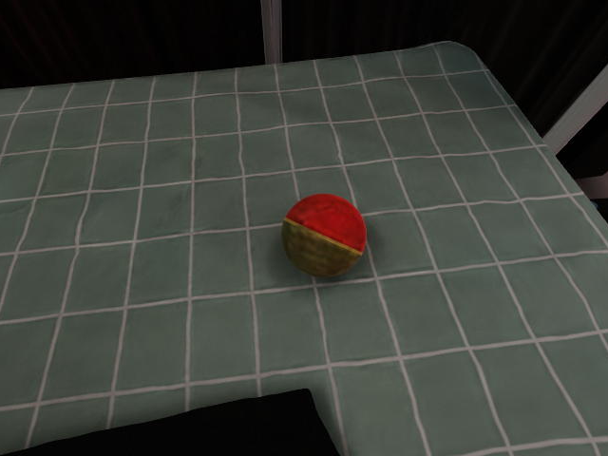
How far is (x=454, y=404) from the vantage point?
0.169 m

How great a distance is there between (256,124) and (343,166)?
0.082 meters

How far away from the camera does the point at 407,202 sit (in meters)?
0.232

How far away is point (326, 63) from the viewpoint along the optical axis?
1.023 ft

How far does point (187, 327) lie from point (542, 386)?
0.627 ft

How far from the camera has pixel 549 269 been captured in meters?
0.211

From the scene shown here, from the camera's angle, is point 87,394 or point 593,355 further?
point 593,355

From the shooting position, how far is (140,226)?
21.8cm

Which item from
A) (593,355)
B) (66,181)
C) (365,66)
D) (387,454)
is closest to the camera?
(387,454)

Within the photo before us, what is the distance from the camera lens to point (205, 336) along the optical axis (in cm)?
18.1

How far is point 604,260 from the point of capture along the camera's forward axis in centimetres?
21.7

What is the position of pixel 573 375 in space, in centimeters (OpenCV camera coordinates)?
(14.1, 7.7, 18.0)

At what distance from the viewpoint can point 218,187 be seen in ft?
0.776

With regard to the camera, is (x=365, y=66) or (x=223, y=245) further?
(x=365, y=66)

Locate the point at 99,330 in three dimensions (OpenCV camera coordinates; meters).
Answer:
(-0.117, 0.058, 0.181)

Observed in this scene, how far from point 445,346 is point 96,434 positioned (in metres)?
0.181

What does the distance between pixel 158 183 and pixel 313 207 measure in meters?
0.132

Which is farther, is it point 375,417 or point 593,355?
point 593,355

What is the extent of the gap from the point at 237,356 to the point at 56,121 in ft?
0.821

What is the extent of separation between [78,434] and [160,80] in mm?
276

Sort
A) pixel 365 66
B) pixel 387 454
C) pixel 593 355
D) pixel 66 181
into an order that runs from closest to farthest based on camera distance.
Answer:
1. pixel 387 454
2. pixel 593 355
3. pixel 66 181
4. pixel 365 66

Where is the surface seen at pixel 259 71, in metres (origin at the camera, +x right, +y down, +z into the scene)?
(-0.042, -0.146, 0.305)

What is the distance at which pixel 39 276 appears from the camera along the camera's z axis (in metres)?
0.197
